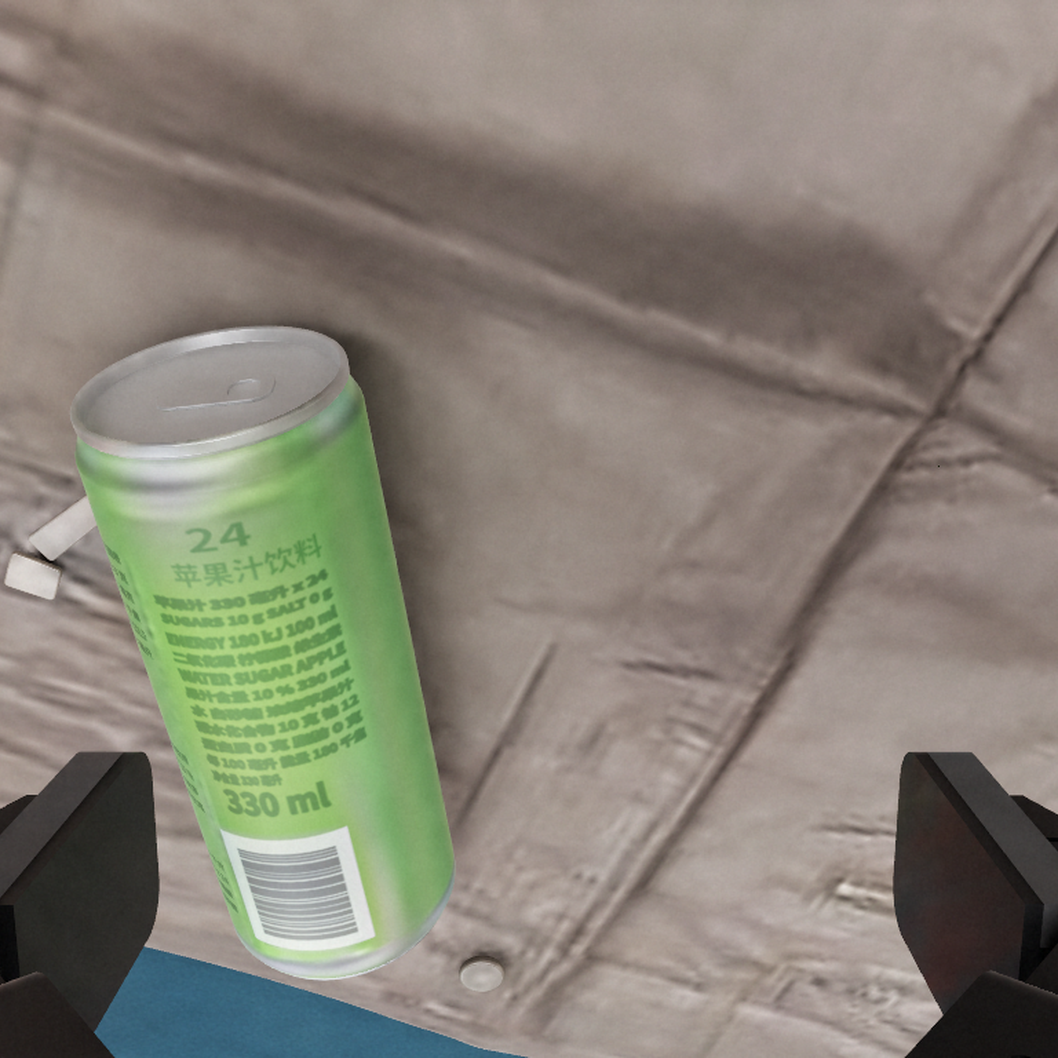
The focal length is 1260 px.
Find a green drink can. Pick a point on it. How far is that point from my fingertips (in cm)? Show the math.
Where the fingertips would meet: at (527, 807), depth ≈ 15.1 cm
Green drink can: at (314, 889), depth ≈ 28.0 cm
Ahead = object depth - fingertip depth = 28.0 - 15.1 = 12.9 cm
Right of the fingertips ≈ -5.0 cm
Down from the fingertips ≈ 4.7 cm
Distance = sqrt(ahead^2 + right^2 + down^2) = sqrt(12.9^2 + (-5.0)^2 + 4.7^2) = 14.6 cm
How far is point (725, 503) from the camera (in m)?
0.297
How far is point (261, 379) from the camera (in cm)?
24.9
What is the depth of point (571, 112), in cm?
24.9
